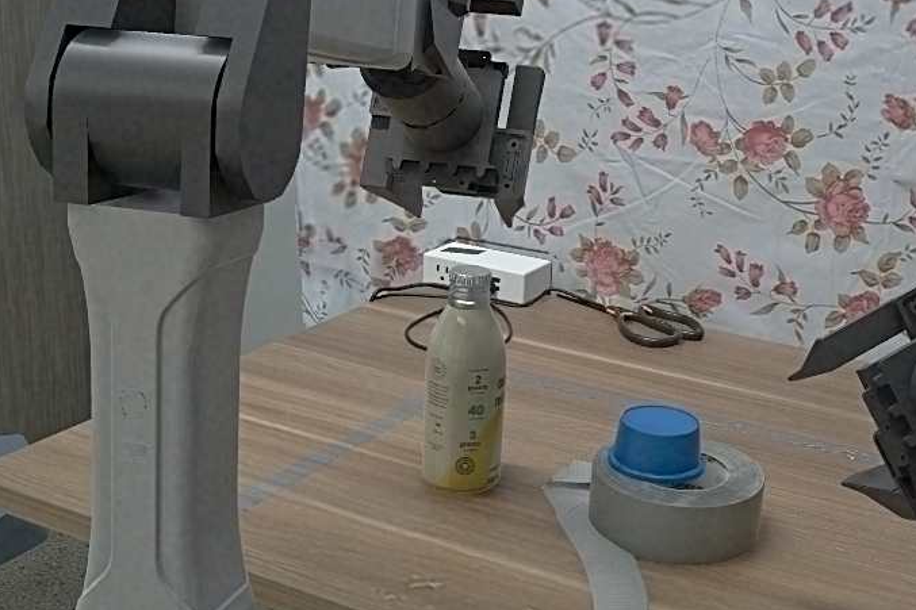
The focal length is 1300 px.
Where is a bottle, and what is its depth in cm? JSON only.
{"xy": [464, 338], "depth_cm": 102.2}
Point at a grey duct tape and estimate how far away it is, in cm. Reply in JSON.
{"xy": [723, 503], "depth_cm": 96.1}
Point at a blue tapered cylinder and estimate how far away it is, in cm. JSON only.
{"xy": [651, 445], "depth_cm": 98.9}
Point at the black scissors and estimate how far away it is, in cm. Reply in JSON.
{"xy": [648, 322], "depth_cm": 149.4}
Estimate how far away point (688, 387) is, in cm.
132.3
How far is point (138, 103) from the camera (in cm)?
49.3
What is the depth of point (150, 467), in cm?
52.9
